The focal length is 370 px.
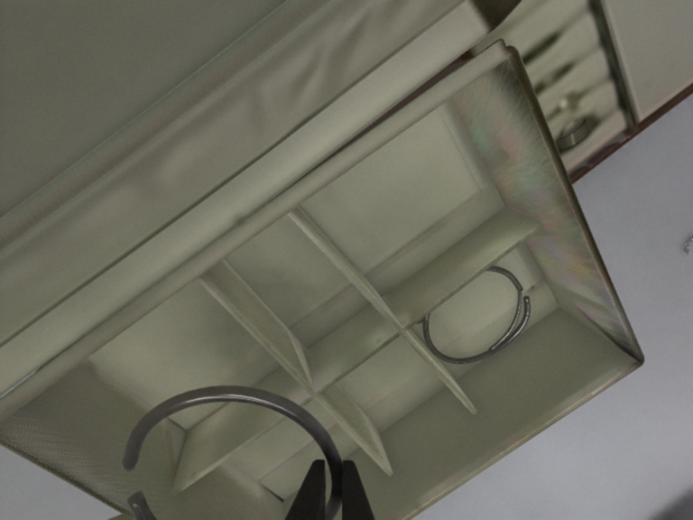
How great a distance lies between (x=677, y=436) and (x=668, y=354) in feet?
0.331

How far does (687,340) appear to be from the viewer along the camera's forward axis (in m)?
0.292

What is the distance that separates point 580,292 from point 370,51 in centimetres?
16.7

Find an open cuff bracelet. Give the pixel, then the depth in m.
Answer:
[245,394], 0.095 m

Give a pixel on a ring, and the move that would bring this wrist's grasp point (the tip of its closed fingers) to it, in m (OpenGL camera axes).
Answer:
[563, 143], offset (0.111, 0.122, -0.074)

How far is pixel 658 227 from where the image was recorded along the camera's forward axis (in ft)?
0.813

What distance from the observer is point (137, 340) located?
7.64 inches

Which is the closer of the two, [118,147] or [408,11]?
[118,147]

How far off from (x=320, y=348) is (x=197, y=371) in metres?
0.069

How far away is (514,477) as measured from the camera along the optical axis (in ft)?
0.993

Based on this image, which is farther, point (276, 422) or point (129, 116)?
point (276, 422)

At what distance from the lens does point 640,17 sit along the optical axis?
17.1 cm

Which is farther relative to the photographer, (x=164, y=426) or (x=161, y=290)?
(x=164, y=426)

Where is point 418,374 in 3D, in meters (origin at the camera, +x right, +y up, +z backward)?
(0.046, -0.074, -0.240)

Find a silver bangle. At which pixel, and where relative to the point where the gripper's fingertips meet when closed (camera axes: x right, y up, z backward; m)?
[495,347], offset (0.101, 0.007, -0.131)

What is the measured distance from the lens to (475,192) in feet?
0.677

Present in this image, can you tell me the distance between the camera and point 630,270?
0.255 meters

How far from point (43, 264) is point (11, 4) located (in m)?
0.070

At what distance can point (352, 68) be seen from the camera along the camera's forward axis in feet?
0.345

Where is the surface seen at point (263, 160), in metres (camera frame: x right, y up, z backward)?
(-0.028, 0.034, -0.125)
